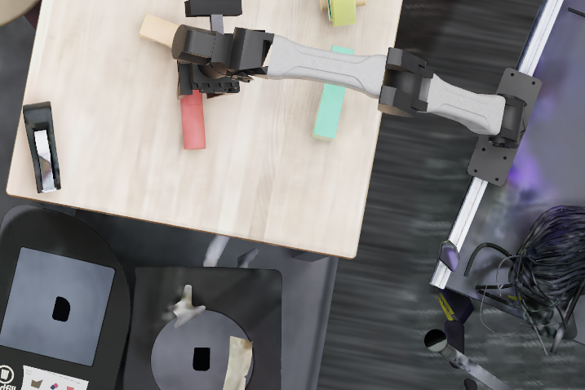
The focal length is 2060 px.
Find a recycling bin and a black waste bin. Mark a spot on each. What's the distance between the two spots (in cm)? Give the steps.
Recycling bin: at (210, 326), depth ≈ 414.0 cm
Black waste bin: at (22, 330), depth ≈ 410.3 cm
Offset across the image ≈ 37.3 cm
Depth offset = 414.0 - 410.3 = 3.7 cm
Straight-line distance = sqrt(offset across the image^2 + depth offset^2) = sqrt(37.3^2 + 3.7^2) = 37.5 cm
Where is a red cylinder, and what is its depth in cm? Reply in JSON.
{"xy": [194, 130], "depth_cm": 343.8}
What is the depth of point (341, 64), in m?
3.199
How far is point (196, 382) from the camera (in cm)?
413.5
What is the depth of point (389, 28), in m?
3.504
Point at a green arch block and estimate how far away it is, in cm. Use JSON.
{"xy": [327, 124], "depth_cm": 341.5}
